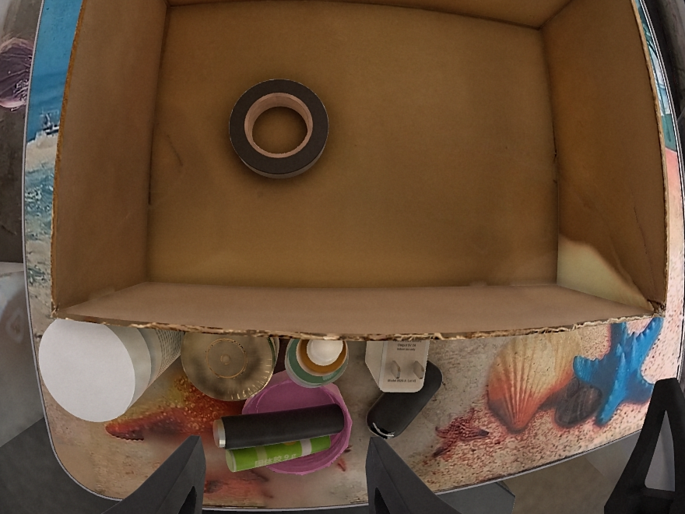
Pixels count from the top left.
Between the black tape roll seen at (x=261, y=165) and the black cylinder seen at (x=304, y=424), the end-of-arm tool is nearest to the black cylinder.
From the hand's current position, pixel (x=329, y=387) is to the right.
Right now, pixel (x=427, y=170) is 199 mm from the gripper tips.
